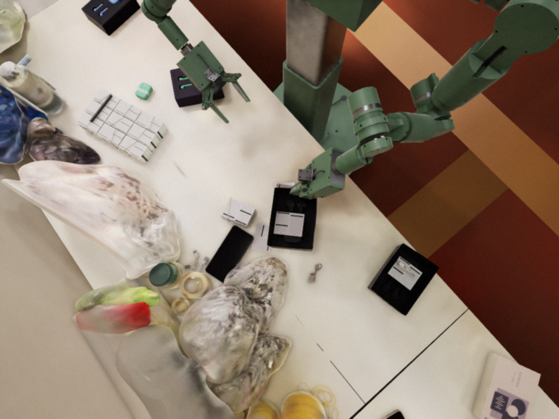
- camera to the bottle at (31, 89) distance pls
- 0.988 meters.
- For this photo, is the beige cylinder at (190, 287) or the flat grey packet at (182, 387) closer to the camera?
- The flat grey packet.
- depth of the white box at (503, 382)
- 0.865 meters.
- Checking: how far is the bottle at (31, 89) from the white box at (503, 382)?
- 1.620 meters.
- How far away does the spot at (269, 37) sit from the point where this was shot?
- 2.035 meters.
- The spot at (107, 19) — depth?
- 1.150 meters.
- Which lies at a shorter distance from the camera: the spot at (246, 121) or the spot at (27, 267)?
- The spot at (27, 267).
